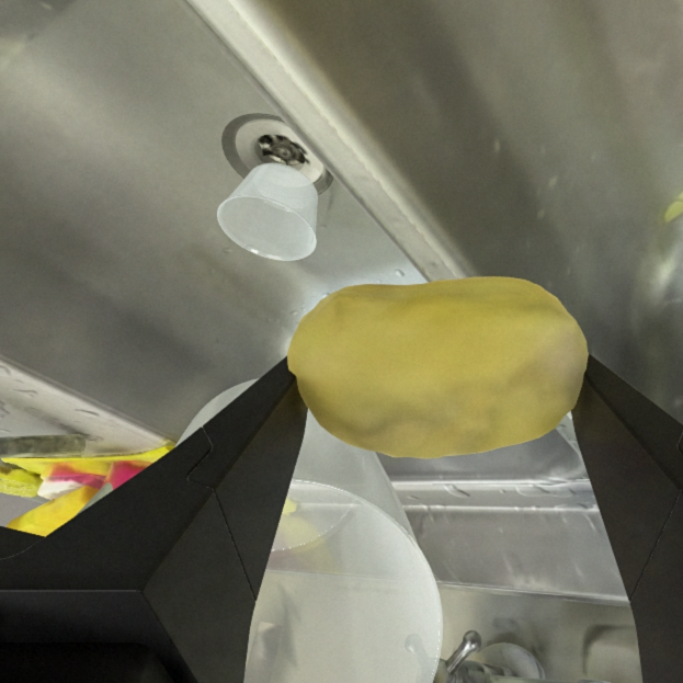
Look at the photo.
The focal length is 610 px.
The straight-line distance between the gripper tips and the small translucent white cup seen at (260,213) is thirteen inches.
